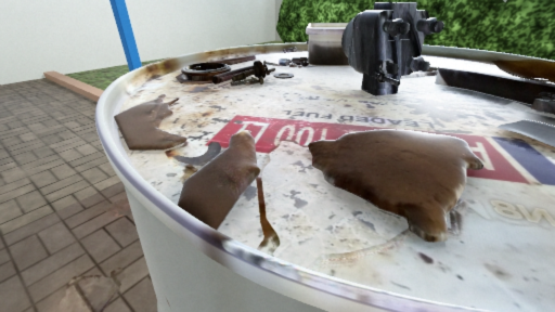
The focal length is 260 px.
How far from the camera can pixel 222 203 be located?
12.3 cm

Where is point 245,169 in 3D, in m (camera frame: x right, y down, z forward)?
(-0.017, 0.007, 0.142)

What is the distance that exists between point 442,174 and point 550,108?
0.632 feet

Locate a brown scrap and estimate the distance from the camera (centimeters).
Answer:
(151, 115), 23.8 centimeters

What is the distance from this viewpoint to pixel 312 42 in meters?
0.417

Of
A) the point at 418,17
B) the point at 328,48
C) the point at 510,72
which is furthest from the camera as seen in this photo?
the point at 328,48

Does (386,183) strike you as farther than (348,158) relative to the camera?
No

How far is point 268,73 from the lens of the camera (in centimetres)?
38.2

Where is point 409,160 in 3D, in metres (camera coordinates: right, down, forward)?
(0.071, 0.003, 0.142)

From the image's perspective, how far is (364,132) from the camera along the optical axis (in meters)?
0.174

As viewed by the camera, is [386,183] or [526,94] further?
[526,94]

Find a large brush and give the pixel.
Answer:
(502, 86)

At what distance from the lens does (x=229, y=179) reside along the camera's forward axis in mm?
136

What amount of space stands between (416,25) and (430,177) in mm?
196

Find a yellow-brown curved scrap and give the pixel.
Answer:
(542, 72)

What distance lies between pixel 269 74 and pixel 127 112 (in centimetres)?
20.6

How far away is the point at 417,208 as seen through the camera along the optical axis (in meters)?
0.118

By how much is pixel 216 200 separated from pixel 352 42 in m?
0.249

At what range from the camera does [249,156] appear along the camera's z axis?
0.516 ft

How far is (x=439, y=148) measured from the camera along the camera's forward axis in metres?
0.152
